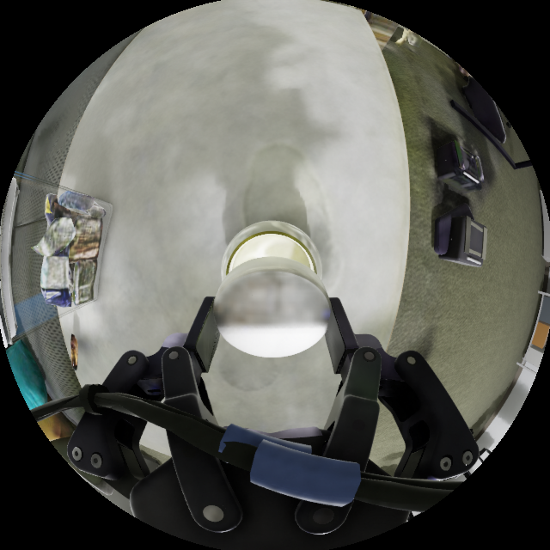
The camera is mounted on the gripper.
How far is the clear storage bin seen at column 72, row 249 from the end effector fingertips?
~21.7cm
